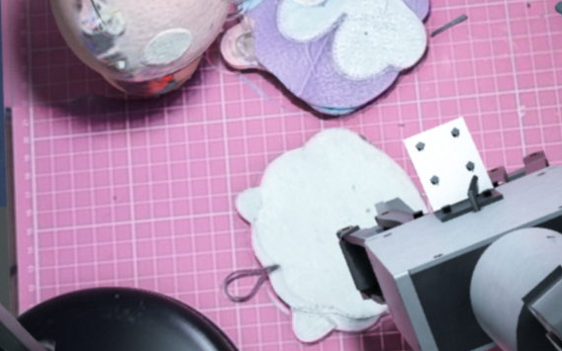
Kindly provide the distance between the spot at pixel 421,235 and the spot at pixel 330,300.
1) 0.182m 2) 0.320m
1)

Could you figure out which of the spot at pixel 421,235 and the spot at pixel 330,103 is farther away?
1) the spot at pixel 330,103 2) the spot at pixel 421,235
1)

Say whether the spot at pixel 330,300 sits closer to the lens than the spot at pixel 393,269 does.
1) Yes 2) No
2)

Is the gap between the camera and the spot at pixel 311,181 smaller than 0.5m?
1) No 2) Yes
1)

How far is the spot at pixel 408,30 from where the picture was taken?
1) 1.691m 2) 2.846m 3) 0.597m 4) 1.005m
4)

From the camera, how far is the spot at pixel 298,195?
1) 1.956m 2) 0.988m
2)

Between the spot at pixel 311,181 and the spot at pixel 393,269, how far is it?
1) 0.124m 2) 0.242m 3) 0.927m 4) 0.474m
2)

